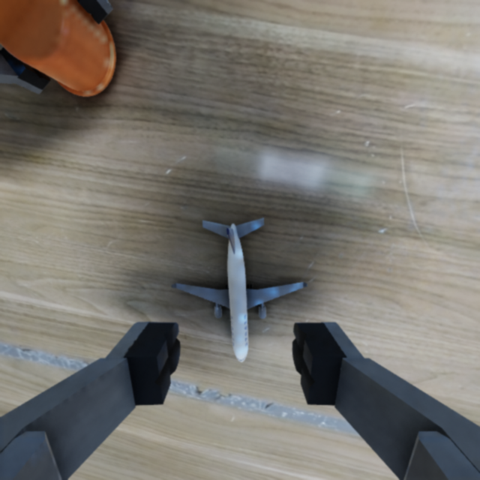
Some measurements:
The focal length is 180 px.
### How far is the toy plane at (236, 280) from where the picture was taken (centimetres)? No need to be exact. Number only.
15

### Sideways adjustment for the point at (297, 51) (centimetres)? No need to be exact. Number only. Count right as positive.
4

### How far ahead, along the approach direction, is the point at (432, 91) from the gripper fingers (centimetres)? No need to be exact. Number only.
9

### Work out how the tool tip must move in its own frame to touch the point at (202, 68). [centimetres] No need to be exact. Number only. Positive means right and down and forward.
[-3, -15, 11]

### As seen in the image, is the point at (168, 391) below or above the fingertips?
Below.

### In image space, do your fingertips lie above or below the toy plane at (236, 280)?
Below.

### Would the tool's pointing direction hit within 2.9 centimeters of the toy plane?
Yes.

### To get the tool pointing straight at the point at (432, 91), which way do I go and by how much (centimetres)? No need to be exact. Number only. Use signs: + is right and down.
[14, -13]

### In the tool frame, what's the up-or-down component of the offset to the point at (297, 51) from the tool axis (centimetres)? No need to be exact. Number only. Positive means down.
-16

